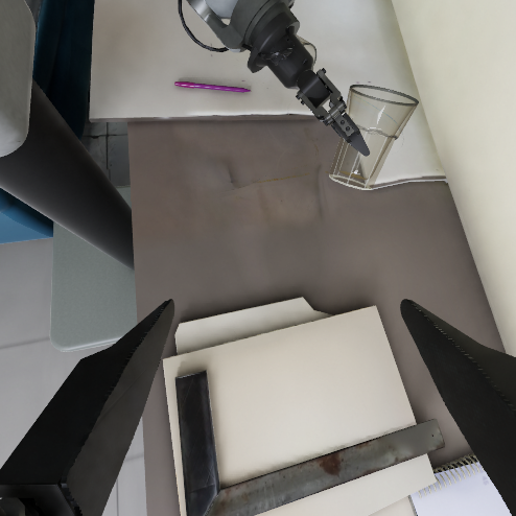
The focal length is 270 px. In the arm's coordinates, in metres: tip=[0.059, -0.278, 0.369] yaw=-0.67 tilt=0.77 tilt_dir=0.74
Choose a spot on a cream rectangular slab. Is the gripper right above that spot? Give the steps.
Cream rectangular slab: pixel (286, 395)
Spot straight below the gripper: (237, 317)
Offset right in the picture ≈ 0.070 m
Offset up in the picture ≈ -0.103 m
Picture right, in the arm's axes = (cos(yaw), sin(yaw)) = (cos(-0.67), sin(-0.67)) = (0.784, -0.621)
Picture up, in the arm's axes = (-sin(yaw), cos(yaw)) = (0.621, 0.784)
Move = offset right * picture right + offset up * picture up = 0.070 * (0.784, -0.621) + (-0.103) * (0.621, 0.784) = (-0.009, -0.124) m
Goal = tip + move = (0.059, -0.278) + (-0.009, -0.124) = (0.050, -0.402) m
Length of the move = sqrt((-0.009)^2 + (-0.124)^2) = 0.124 m
Lined up (within 0.02 m)? 0.124 >= 0.02, so no
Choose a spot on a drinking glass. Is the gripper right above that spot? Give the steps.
Drinking glass: pixel (393, 110)
Spot straight below the gripper: (237, 317)
Offset right in the picture ≈ 0.164 m
Offset up in the picture ≈ 0.228 m
Picture right, in the arm's axes = (cos(yaw), sin(yaw)) = (cos(-0.67), sin(-0.67)) = (0.784, -0.621)
Picture up, in the arm's axes = (-sin(yaw), cos(yaw)) = (0.621, 0.784)
Move = offset right * picture right + offset up * picture up = 0.164 * (0.784, -0.621) + 0.228 * (0.621, 0.784) = (0.270, 0.077) m
Goal = tip + move = (0.059, -0.278) + (0.270, 0.077) = (0.329, -0.201) m
Length of the move = sqrt(0.270^2 + 0.077^2) = 0.281 m
Lined up (within 0.02 m)? 0.281 >= 0.02, so no
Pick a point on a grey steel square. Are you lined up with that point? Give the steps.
Grey steel square: pixel (200, 497)
Spot straight below the gripper: (237, 317)
Offset right in the picture ≈ -0.039 m
Offset up in the picture ≈ -0.202 m
Picture right, in the arm's axes = (cos(yaw), sin(yaw)) = (cos(-0.67), sin(-0.67)) = (0.784, -0.621)
Picture up, in the arm's axes = (-sin(yaw), cos(yaw)) = (0.621, 0.784)
Move = offset right * picture right + offset up * picture up = -0.039 * (0.784, -0.621) + (-0.202) * (0.621, 0.784) = (-0.156, -0.134) m
Goal = tip + move = (0.059, -0.278) + (-0.156, -0.134) = (-0.097, -0.412) m
Length of the move = sqrt((-0.156)^2 + (-0.134)^2) = 0.206 m
Lined up (within 0.02 m)? 0.206 >= 0.02, so no
